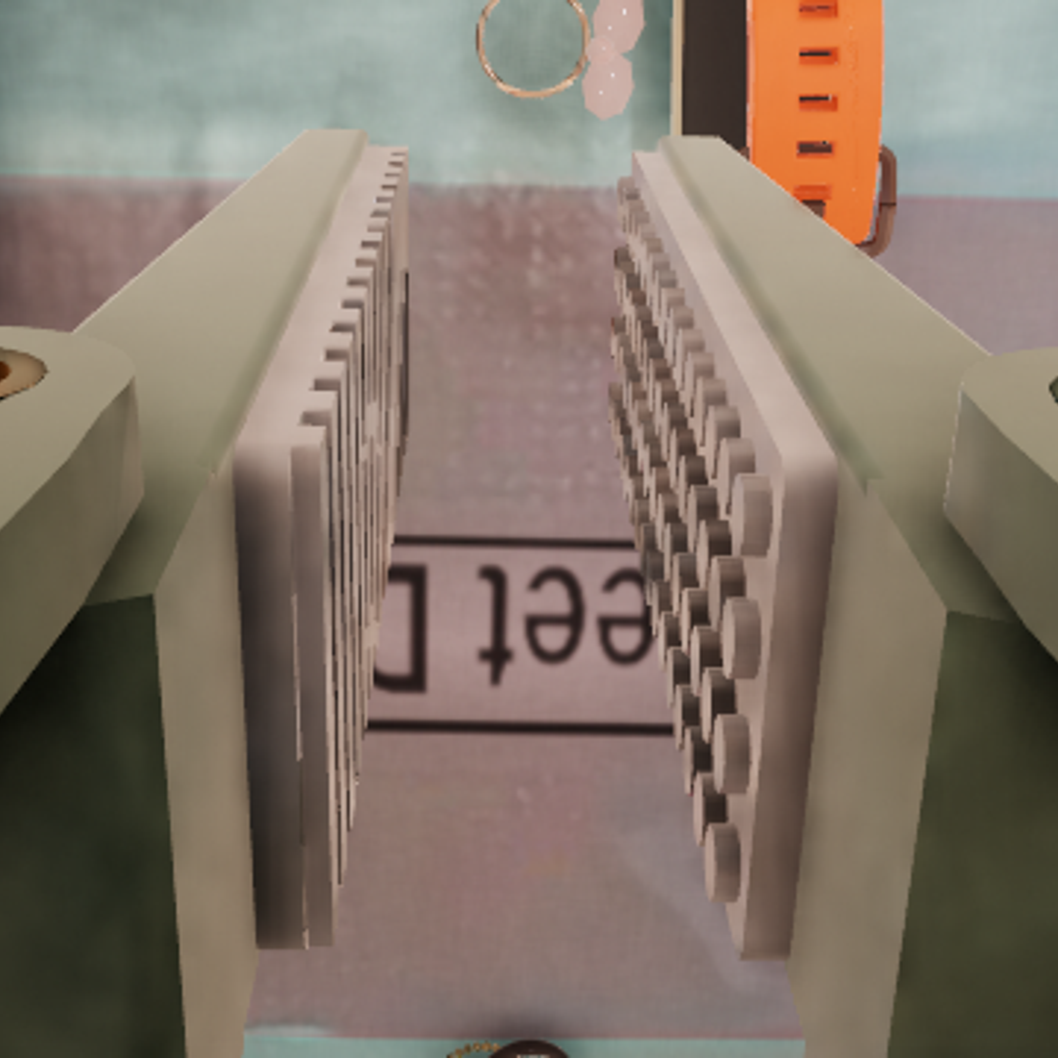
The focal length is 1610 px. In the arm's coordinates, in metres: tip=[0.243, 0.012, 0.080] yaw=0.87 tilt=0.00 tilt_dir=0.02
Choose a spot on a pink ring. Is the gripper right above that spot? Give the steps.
Pink ring: pixel (618, 22)
Spot straight below the gripper: (497, 58)
Error right in the image ≈ 0.019 m
Error up in the image ≈ 0.007 m
Image right, in the arm's axes = (cos(yaw), sin(yaw)) = (cos(0.87), sin(0.87)) = (0.645, 0.764)
Image up, in the arm's axes = (-sin(yaw), cos(yaw)) = (-0.764, 0.645)
Move = error right * image right + error up * image up = 0.019 * (0.645, 0.764) + 0.007 * (-0.764, 0.645) = (0.007, 0.019) m
Target = tip + move = (0.243, 0.012) + (0.007, 0.019) = (0.250, 0.031) m
Distance to move = sqrt(0.007^2 + 0.019^2) = 0.02025 m
Lined up (within 0.02 m)? 0.02025 >= 0.02, so no
